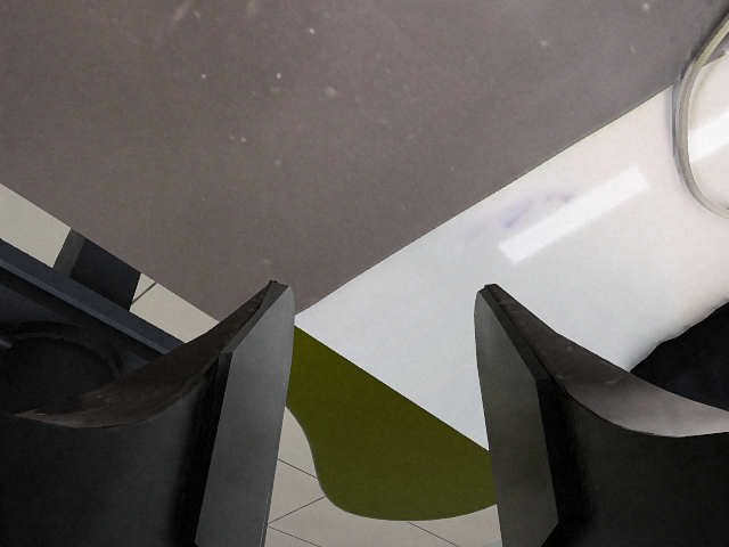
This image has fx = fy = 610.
the spot at (x=534, y=163) camera distance - 0.28 m
the cable at (x=684, y=109) distance from lens - 0.26 m
the spot at (x=638, y=10) distance from lens - 0.23 m
